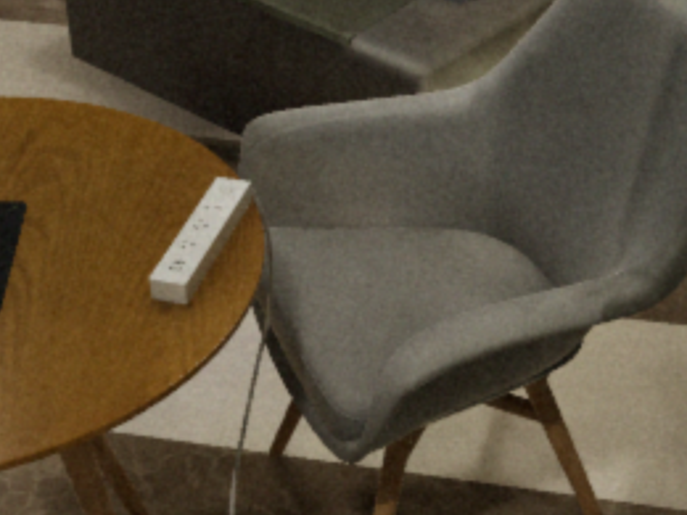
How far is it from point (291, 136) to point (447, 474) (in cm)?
68.4

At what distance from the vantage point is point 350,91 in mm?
3207

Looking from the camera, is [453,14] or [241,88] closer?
[453,14]

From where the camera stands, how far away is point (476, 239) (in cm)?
242.0

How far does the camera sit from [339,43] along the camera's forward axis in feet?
10.38

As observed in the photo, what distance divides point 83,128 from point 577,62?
0.76 meters

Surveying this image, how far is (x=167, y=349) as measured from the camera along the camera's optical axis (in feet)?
5.59

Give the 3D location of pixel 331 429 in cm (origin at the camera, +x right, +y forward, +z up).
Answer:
(-1.6, 206.7, -24.1)

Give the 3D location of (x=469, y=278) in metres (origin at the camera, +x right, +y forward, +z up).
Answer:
(0.196, 2.297, -0.033)

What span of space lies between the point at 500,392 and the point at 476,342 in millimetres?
257

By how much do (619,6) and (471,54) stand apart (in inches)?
36.42

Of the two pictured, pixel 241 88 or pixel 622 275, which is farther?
pixel 241 88

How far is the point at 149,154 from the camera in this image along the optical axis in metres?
2.06

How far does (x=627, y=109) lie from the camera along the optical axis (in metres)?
2.20

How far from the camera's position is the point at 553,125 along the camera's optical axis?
2.33 metres

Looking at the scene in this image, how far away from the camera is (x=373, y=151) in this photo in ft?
7.90

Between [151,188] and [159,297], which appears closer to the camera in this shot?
[159,297]
